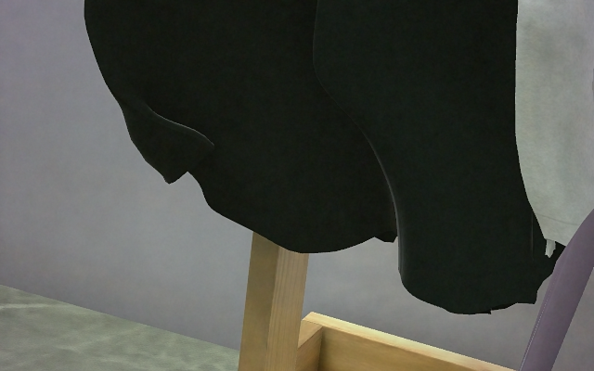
The distance between the lens and the surface at (61, 354) is ninety-six centimetres.
Weighing the surface at (248, 138) against the surface at (533, 340) for camera distance, the nearer is the surface at (533, 340).
The segment joining the surface at (365, 99) and the surface at (508, 160) has a length of seven centimetres.
Along the camera's viewing axis, the surface at (365, 99) is sixty-four centimetres out.
As for the surface at (70, 340) and the surface at (156, 159), the farther away is the surface at (70, 340).
